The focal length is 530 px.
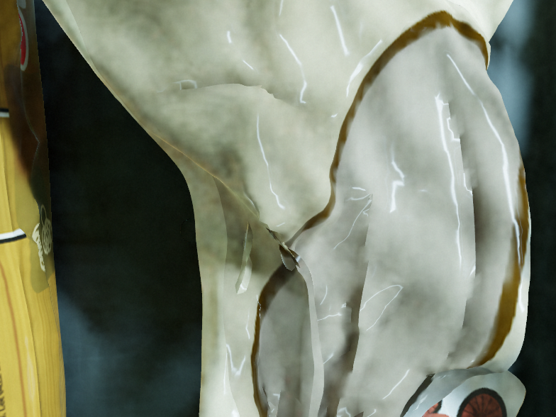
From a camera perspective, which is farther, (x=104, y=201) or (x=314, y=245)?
(x=104, y=201)

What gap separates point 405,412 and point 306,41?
0.264ft

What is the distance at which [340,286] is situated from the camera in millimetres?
111

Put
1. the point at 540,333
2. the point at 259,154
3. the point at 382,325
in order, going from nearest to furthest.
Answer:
1. the point at 259,154
2. the point at 382,325
3. the point at 540,333

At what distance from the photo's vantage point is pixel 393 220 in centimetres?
10.9

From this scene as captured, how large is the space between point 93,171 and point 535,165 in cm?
13.9

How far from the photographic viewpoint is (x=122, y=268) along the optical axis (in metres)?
0.173

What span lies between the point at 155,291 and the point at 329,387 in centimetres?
7.8

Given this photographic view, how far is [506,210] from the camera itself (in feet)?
0.348

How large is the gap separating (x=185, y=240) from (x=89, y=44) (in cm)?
8.5

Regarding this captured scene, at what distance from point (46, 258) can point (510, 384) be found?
0.137 metres

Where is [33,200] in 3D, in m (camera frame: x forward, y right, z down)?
(0.142, -0.066, -0.002)

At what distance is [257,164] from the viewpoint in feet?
0.291

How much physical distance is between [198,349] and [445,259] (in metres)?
0.097

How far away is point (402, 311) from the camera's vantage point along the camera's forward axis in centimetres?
10.8

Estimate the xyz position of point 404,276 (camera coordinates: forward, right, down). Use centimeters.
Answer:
(10.8, 2.6, 1.4)

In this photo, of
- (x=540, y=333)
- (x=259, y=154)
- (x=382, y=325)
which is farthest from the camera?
(x=540, y=333)

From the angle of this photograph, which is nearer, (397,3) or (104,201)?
(397,3)

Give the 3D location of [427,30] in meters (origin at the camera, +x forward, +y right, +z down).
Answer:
(0.108, 0.030, -0.036)

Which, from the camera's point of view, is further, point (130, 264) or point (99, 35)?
point (130, 264)

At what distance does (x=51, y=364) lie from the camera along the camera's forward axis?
0.145 m

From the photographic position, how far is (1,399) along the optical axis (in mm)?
126

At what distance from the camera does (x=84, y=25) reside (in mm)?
95
